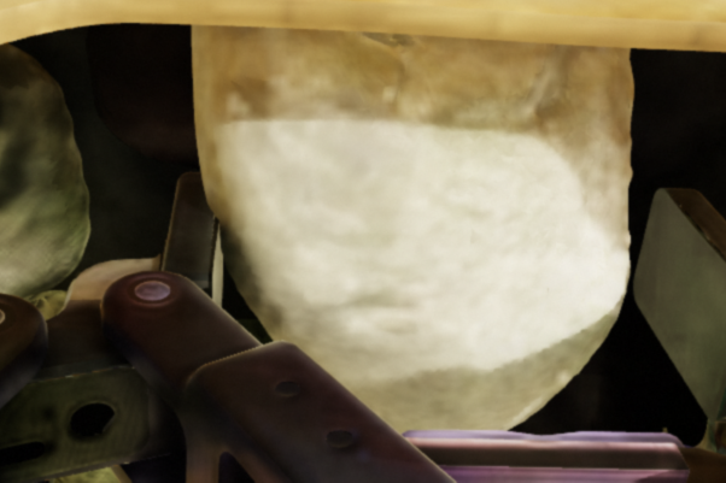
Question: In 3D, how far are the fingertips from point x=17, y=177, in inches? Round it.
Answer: 3 in

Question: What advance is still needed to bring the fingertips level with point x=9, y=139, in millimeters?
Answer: 31 mm

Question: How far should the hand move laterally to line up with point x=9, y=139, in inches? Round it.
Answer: Left 3 in

